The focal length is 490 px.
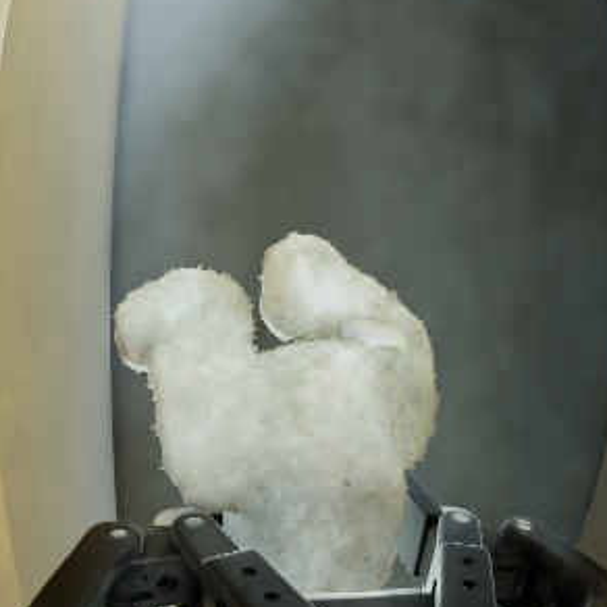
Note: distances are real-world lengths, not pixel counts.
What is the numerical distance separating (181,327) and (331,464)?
2.51 inches

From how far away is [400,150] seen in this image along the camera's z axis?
327mm

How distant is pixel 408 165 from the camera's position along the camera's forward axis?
328 millimetres

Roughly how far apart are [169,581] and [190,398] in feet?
0.15

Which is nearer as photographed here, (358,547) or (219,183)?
(358,547)

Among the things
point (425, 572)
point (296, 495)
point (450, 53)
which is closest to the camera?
point (296, 495)

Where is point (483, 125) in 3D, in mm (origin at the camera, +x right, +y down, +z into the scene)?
(133, -137, 336)

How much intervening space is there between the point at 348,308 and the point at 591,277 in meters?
0.31

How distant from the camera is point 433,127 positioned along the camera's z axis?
0.33 metres

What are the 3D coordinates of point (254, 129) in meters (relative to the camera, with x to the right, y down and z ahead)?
(-0.028, -0.116, 0.311)

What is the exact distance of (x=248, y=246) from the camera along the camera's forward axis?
31.3cm

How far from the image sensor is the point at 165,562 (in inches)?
3.87

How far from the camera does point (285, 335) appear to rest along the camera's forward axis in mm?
160

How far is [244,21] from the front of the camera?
306 mm

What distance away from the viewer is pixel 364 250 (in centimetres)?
32.5

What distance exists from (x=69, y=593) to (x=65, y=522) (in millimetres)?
144

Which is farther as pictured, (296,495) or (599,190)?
(599,190)

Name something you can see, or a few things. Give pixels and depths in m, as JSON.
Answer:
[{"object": "white fluffy toy", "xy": [323, 516], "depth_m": 0.103}]
